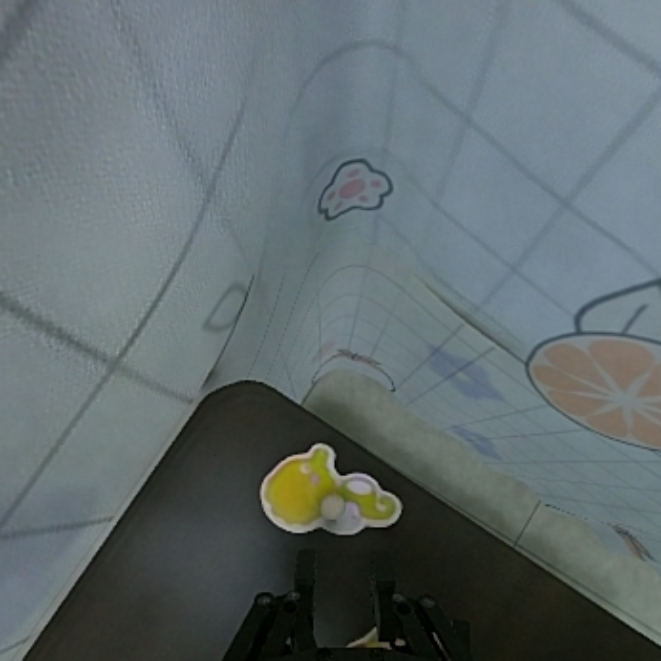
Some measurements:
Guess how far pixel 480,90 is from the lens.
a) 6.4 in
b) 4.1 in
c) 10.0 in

c

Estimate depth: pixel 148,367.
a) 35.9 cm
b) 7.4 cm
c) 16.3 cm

c

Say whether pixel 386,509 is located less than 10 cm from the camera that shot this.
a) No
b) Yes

a

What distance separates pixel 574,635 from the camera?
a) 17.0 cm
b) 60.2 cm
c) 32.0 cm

a

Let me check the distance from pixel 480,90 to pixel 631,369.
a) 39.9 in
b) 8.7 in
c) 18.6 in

b

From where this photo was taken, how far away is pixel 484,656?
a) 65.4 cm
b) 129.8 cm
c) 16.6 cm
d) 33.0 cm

c

